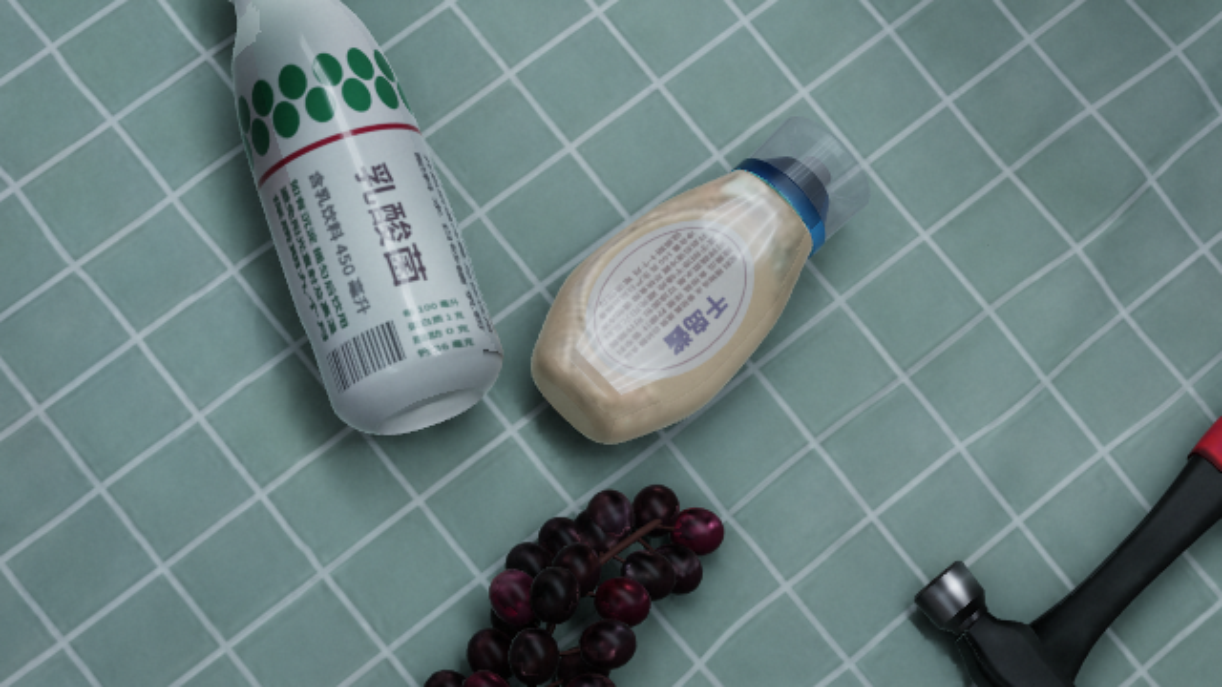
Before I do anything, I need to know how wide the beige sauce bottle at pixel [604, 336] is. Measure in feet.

0.2 ft

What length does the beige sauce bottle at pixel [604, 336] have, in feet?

0.4 ft

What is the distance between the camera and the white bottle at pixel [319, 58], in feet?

4.6 ft

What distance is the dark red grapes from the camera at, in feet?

4.6 ft

